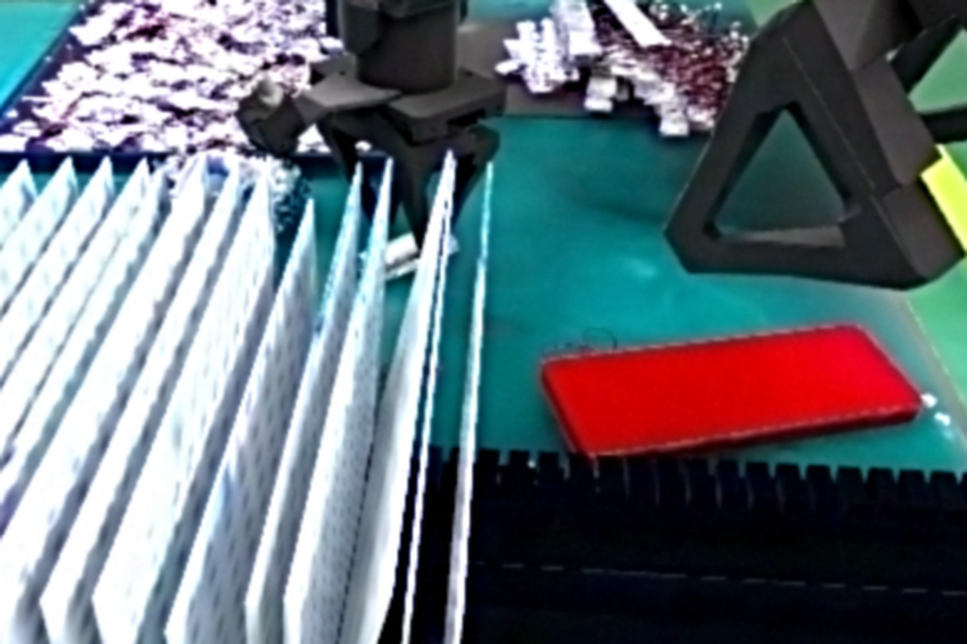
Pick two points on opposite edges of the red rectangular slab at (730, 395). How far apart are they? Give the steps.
Real span ≈ 17.4 cm
Opposite edges: (554, 416), (904, 375)
Span in the image = √((904 − 554)² + (416 − 375)²) = 352 px
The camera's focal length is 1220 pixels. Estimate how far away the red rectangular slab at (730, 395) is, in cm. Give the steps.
Distance = focal length × real span ÷ span in the image = 1220 × 17.4 ÷ 352 = 60.3 cm
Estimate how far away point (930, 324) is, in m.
2.23
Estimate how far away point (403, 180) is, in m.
0.66
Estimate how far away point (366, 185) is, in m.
0.72
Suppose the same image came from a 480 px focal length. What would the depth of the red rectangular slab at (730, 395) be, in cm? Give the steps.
Distance = focal length × real span ÷ span in the image = 480 × 17.4 ÷ 352 = 23.7 cm
